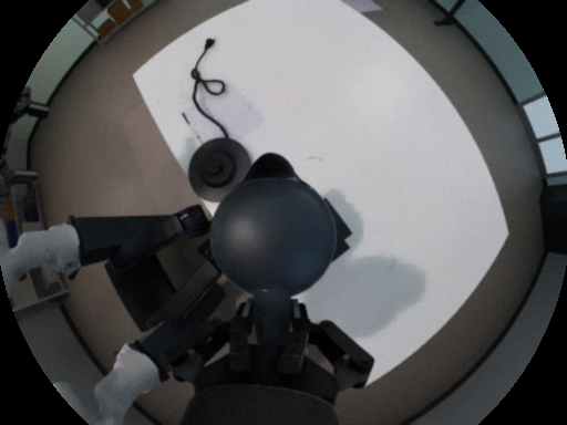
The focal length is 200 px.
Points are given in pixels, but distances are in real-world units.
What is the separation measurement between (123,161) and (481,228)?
2138 millimetres

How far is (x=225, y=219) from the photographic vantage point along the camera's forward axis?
0.538 ft

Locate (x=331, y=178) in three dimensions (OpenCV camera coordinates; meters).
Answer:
(0.105, -0.074, 0.422)

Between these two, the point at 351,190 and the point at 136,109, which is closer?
the point at 351,190

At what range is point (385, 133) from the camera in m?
0.419

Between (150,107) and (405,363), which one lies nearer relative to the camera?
(150,107)

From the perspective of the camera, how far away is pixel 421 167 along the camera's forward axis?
16.44 inches

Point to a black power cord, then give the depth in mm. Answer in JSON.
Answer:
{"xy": [198, 79], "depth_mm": 409}

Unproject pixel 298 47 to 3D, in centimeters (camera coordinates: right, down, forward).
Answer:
(4.2, -46.6, 42.2)

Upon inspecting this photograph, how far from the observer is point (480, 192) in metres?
0.413

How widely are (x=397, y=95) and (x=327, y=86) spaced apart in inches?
7.98

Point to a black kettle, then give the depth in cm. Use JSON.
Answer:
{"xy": [267, 260], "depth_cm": 15.8}

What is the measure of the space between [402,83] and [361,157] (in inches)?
11.74

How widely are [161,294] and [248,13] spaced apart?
1188mm

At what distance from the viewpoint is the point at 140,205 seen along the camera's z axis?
119.8cm

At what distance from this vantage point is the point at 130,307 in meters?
0.745

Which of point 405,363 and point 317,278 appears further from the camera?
point 405,363

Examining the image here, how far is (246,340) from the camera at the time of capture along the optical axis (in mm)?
110

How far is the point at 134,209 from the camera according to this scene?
3.933 feet
